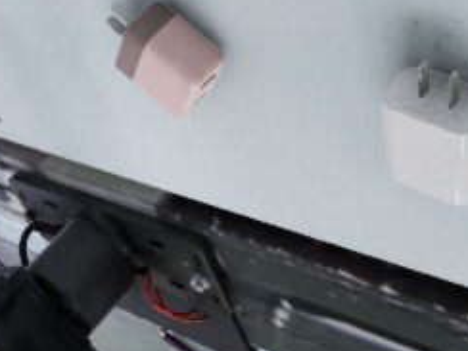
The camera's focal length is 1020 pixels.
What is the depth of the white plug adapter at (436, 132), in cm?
41.6
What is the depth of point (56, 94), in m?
0.640
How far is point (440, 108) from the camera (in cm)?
39.0
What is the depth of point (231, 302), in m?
0.657
